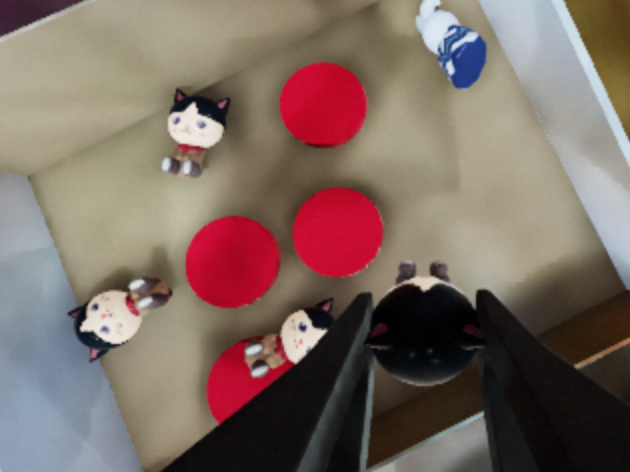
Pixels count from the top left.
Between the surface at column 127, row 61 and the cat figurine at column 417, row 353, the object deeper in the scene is the surface at column 127, row 61.
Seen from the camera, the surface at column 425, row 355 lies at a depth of 95 millimeters.
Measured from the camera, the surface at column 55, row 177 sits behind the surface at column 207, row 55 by 44 millimeters.
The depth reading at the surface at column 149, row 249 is 263 millimeters.
